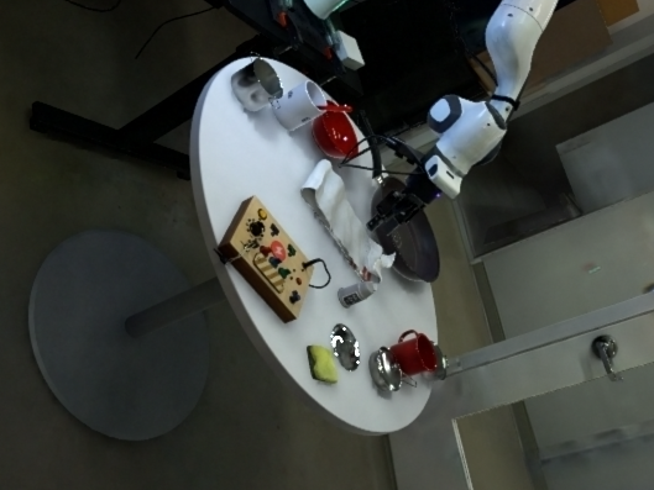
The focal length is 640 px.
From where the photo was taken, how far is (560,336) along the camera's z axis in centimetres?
240.6

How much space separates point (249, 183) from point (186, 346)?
88.1cm

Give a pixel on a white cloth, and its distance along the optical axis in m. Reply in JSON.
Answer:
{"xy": [345, 224], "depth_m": 1.483}

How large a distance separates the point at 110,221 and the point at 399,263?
0.89m

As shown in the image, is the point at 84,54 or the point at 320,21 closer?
the point at 320,21

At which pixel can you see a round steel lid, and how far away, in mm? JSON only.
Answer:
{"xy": [388, 374], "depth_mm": 1353}

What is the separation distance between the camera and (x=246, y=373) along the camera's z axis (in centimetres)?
218.6

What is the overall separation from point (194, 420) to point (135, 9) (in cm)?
152.8

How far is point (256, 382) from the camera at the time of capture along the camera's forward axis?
221.2 centimetres

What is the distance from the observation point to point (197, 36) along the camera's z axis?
2.71 meters

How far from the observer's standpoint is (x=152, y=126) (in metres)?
1.92

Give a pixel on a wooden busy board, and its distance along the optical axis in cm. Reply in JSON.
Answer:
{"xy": [255, 261], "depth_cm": 110.9}

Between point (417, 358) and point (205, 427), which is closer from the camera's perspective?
point (417, 358)

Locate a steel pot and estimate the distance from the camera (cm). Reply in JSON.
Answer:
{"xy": [262, 78], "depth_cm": 137.8}

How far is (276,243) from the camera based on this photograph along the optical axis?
3.891 ft

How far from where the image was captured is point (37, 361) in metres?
1.57

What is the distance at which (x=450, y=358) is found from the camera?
8.678 ft

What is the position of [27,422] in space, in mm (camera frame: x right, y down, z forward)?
(-672, 400, 1514)

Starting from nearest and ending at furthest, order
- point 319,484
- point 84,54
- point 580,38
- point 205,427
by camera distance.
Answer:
point 205,427, point 84,54, point 319,484, point 580,38

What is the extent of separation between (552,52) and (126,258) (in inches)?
71.80

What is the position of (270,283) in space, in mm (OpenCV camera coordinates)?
(-98, 66, 1127)

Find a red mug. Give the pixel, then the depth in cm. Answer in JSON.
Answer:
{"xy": [417, 353], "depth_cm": 140.8}
